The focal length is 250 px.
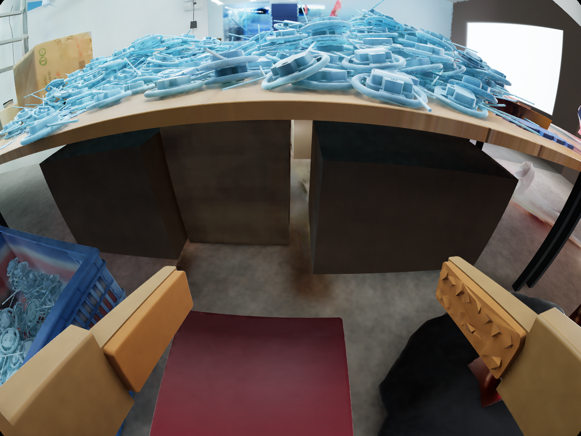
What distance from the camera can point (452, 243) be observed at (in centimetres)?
91.1

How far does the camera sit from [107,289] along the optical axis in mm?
534

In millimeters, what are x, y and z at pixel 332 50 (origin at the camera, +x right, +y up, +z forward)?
(83, 332, 409)

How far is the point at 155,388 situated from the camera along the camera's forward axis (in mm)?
596

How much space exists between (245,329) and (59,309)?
433 mm

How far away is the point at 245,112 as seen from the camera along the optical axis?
25.1 centimetres

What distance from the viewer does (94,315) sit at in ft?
1.565

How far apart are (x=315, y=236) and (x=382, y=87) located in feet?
2.359

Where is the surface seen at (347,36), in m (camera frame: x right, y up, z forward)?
(0.137, 0.433, 0.472)

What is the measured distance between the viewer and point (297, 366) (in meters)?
0.320

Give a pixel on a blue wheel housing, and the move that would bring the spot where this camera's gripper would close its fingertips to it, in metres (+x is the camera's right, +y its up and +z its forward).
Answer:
[37,131], offset (-0.417, 0.160, 0.169)

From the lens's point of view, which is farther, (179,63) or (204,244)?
(204,244)

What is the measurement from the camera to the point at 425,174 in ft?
2.373

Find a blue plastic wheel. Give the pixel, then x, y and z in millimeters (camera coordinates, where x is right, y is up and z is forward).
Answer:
[292,69], at (3, 193, 282)

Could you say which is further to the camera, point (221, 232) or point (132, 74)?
point (221, 232)

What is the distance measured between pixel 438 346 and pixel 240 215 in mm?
892

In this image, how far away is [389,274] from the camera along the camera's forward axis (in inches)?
39.71

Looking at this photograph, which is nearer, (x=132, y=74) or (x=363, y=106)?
(x=363, y=106)

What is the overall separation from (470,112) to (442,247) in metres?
0.807
